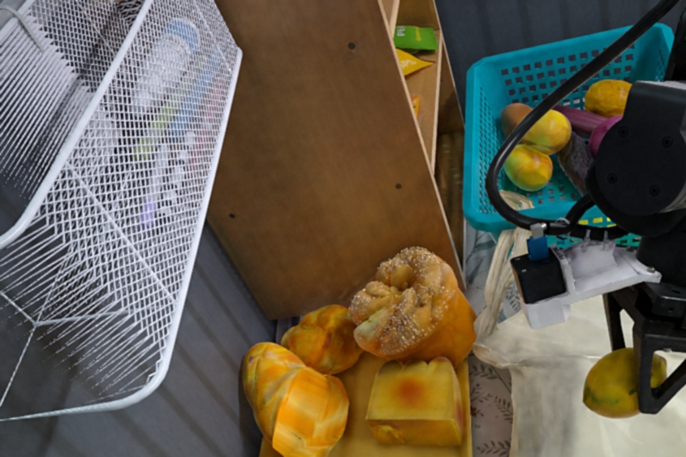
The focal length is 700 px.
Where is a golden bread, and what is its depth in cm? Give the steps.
Pixel: (312, 422)
Endpoints: (267, 441), (309, 367)
Size in the image = √((309 − 267)² + (441 − 367)²) = 85 px
Actual size ≈ 8.7 cm
Depth = focal length × actual size / size in the image = 700 × 8.7 / 85 = 71.6 cm
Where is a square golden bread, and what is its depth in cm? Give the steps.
Pixel: (393, 409)
Endpoints: (369, 401), (461, 401)
Size in the image = 461 − 369 = 92 px
Actual size ≈ 9.1 cm
Depth = focal length × actual size / size in the image = 700 × 9.1 / 92 = 69.2 cm
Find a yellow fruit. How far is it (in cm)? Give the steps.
Pixel: (614, 399)
Endpoints: (605, 355), (612, 418)
Size in the image = √((612 − 605)² + (418 − 355)²) = 63 px
Actual size ≈ 4.7 cm
Depth = focal length × actual size / size in the image = 700 × 4.7 / 63 = 52.2 cm
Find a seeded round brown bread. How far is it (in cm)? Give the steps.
Pixel: (442, 321)
Endpoints: (373, 279), (465, 357)
Size in the image = √((465 − 373)² + (357 − 279)²) = 121 px
Actual size ≈ 12.8 cm
Depth = focal length × actual size / size in the image = 700 × 12.8 / 121 = 74.0 cm
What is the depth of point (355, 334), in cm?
71.0
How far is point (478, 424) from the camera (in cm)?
69.3
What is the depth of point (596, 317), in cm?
69.8
